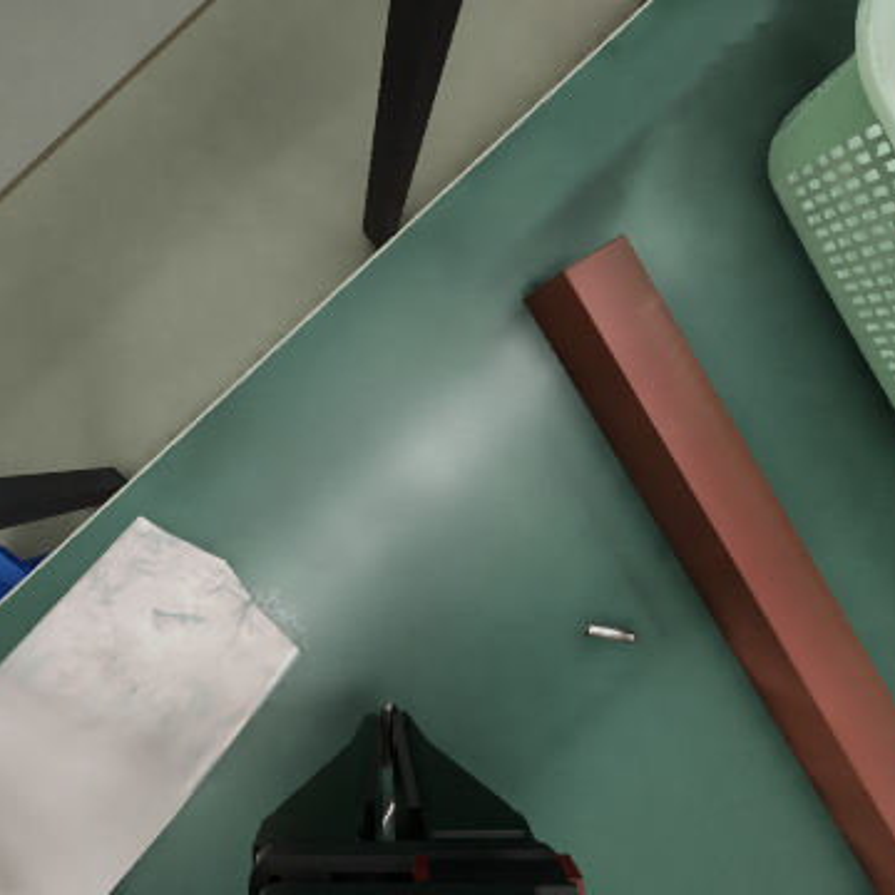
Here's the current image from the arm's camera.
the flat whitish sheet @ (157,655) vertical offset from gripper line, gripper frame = 0.026 m up
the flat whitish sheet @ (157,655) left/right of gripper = left
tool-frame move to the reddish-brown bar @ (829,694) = 0.160 m right, 0.016 m up and 0.010 m forward
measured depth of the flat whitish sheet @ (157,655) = 0.214 m
